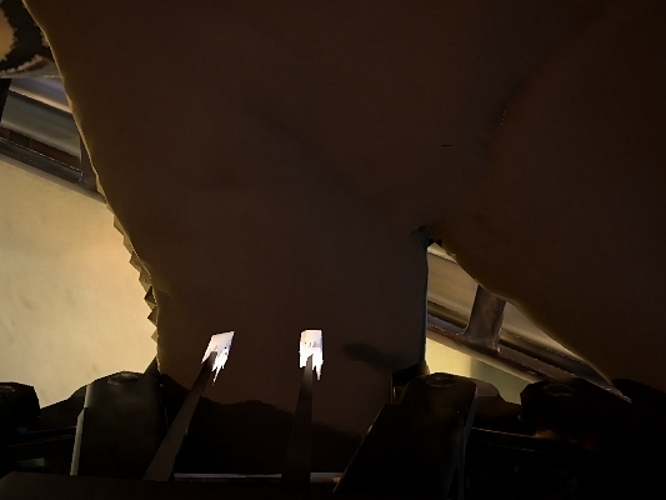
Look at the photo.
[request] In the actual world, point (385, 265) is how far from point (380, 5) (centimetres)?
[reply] 4.5 centimetres
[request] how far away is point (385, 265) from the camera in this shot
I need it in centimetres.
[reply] 15.9 centimetres
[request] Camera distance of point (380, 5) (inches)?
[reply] 5.9 inches
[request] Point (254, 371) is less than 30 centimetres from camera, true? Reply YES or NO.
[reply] YES
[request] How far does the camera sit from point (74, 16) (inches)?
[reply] 5.7 inches
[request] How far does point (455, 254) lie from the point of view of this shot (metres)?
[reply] 0.171 metres
